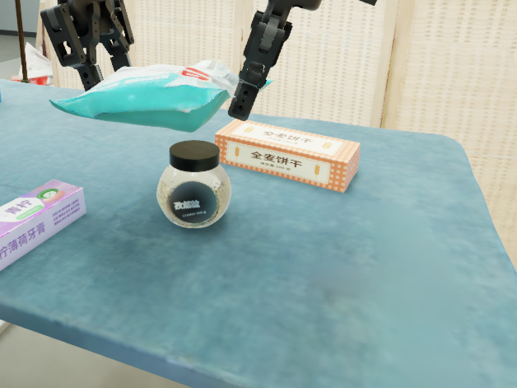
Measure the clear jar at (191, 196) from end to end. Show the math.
True size ≈ 9.5 cm
Edge pixels: (156, 196), (231, 196)
Size in the image = 231 - 156 = 75 px
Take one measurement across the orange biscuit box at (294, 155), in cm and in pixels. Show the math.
True size ≈ 23.3 cm
Edge pixels: (215, 140), (357, 168)
Size in the image = √((357 - 215)² + (168 - 140)²) = 145 px
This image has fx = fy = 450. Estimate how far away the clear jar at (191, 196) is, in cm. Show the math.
Distance = focal length · true size / size in the image = 450 · 9.5 / 75 = 57.0 cm
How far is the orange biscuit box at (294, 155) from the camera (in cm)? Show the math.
Distance = focal length · true size / size in the image = 450 · 23.3 / 145 = 72.3 cm
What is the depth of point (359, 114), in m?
1.298
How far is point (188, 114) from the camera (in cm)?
41.1
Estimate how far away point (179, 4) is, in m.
1.596
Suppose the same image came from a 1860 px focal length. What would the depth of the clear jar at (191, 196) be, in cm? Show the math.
Distance = focal length · true size / size in the image = 1860 · 9.5 / 75 = 235.6 cm
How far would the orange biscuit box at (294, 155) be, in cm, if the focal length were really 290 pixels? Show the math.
Distance = focal length · true size / size in the image = 290 · 23.3 / 145 = 46.6 cm
